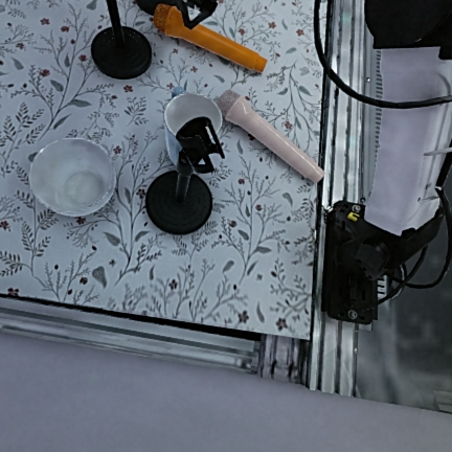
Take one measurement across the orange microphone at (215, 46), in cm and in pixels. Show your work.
Actual size ≈ 23.1 cm
Edge pixels: (155, 12), (262, 72)
Size in the image = sqrt((262 - 155)^2 + (72 - 12)^2) = 123 px
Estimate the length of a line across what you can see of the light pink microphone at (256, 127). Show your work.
Actual size ≈ 23.2 cm
Edge pixels: (221, 95), (316, 182)
Size in the image = sqrt((316 - 221)^2 + (182 - 95)^2) = 129 px
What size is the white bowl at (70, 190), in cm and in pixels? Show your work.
Actual size ≈ 12.2 cm
Edge pixels: (43, 147), (102, 206)
Size in the image = sqrt((102 - 43)^2 + (206 - 147)^2) = 83 px
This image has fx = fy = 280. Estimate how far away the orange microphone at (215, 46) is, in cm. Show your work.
Distance = focal length * actual size / size in the image = 280 * 23.1 / 123 = 52.6 cm
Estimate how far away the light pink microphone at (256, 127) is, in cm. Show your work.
Distance = focal length * actual size / size in the image = 280 * 23.2 / 129 = 50.4 cm
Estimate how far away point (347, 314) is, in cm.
44.3
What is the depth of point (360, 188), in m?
0.547
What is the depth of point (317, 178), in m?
0.506
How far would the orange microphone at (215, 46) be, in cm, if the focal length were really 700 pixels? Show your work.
Distance = focal length * actual size / size in the image = 700 * 23.1 / 123 = 131.5 cm
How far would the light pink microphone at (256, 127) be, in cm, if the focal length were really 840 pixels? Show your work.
Distance = focal length * actual size / size in the image = 840 * 23.2 / 129 = 151.1 cm
